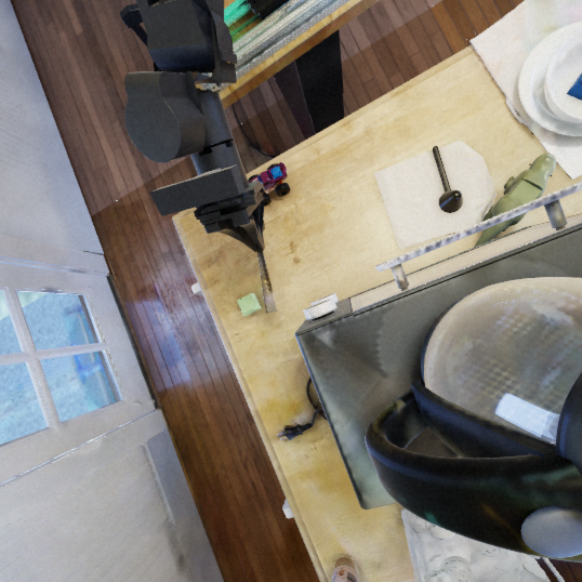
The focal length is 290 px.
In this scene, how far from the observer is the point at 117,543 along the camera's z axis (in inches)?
43.84

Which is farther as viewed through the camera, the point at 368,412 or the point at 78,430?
the point at 78,430

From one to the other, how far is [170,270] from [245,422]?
920mm

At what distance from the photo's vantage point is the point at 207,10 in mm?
293

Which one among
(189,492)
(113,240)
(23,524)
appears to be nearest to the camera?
(23,524)

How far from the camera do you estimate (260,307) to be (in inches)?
21.51

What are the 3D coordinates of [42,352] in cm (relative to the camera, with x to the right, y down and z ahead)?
(-102.4, 25.8, 121.8)

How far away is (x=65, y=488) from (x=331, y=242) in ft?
4.294

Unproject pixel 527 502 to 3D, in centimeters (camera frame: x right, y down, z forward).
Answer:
(9.2, 8.2, 10.6)

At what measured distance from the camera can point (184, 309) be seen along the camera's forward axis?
161.6cm

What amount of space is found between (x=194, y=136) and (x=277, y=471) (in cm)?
54.5

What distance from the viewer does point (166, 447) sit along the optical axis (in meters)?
1.518

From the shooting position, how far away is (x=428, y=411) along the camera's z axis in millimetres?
210

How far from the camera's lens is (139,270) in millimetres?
1700

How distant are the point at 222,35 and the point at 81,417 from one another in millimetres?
1471

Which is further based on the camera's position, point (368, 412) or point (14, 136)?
point (14, 136)

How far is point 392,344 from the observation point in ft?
0.983
